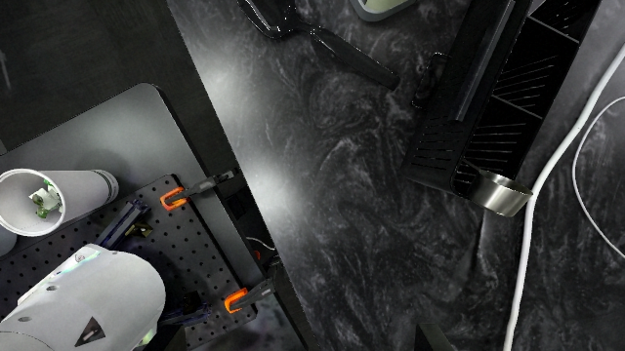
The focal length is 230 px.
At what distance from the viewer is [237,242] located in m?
0.42

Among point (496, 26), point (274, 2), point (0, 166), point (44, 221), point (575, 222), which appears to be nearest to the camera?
point (496, 26)

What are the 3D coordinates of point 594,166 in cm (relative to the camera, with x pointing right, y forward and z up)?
(41.3, 34.0, 1.4)

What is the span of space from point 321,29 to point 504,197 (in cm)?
25.6

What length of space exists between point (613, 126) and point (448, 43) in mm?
273

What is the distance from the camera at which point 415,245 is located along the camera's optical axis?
34.4cm

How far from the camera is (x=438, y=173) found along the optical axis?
0.784 feet

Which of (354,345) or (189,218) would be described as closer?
(354,345)

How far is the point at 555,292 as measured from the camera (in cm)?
36.3

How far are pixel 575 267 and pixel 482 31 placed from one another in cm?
38.8

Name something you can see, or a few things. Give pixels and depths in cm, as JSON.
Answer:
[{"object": "short metal cylinder", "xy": [490, 188], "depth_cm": 19.4}, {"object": "black spoon", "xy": [281, 22], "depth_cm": 29.7}, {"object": "crumpled wrappers", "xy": [48, 202], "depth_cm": 30.7}, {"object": "white power cable", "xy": [570, 136], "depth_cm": 32.2}, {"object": "black divided organizer box", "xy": [473, 78], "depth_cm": 22.8}]

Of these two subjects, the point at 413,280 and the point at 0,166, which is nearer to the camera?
the point at 413,280

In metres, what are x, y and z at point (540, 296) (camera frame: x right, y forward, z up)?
(0.357, 0.363, -0.190)

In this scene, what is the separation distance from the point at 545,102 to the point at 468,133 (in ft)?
0.26

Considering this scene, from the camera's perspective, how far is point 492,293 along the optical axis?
1.179 ft

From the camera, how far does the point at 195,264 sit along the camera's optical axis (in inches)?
16.18

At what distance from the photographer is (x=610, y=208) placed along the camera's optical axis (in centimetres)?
34.9

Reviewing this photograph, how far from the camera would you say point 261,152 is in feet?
1.04
